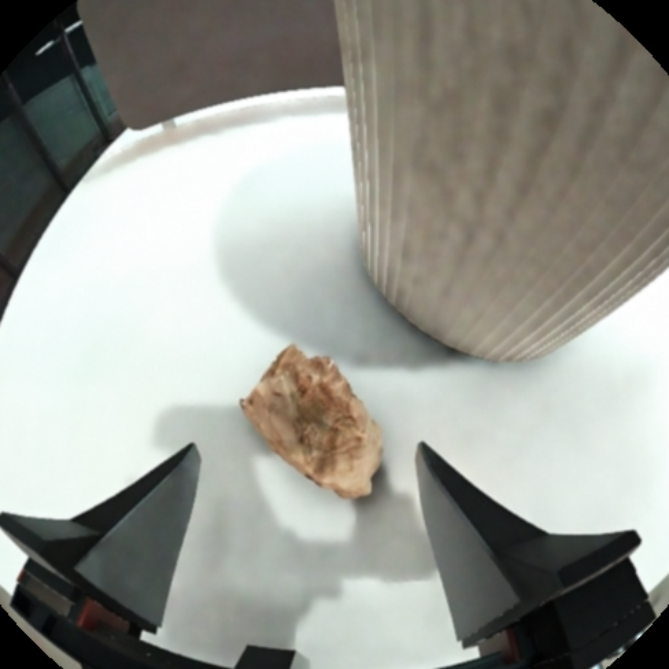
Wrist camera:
The depth of the spot at (418, 268) minus the depth of the spot at (374, 122) comes out to 3.8 cm.
Measured from the camera, the spot at (366, 451) is 11.7 cm away.
The depth of the spot at (546, 206) is 6.3 cm.
